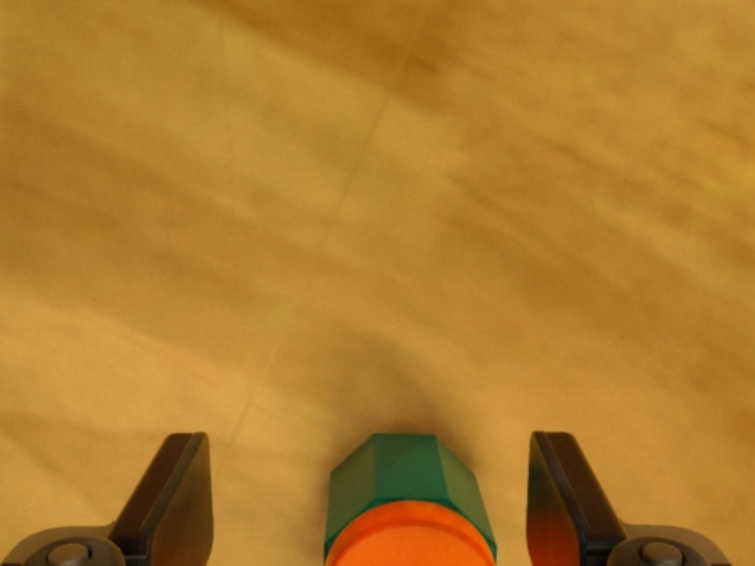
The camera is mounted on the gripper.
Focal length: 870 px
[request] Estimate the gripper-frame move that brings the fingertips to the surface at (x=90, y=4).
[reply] 6.4 centimeters left, then 8.4 centimeters up, then 6.8 centimeters forward.
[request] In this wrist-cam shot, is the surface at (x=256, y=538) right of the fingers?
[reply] Nope.
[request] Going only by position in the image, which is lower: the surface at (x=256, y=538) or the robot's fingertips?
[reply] The surface at (x=256, y=538).
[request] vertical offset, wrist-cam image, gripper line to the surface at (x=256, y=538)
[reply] 4.9 centimeters down.
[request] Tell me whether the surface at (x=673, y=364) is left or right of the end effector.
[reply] Right.
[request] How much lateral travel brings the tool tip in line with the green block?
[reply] 0.7 centimeters right.
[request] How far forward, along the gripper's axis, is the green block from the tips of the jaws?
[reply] 4.2 centimeters.
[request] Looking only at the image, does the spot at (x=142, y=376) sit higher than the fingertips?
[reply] Yep.
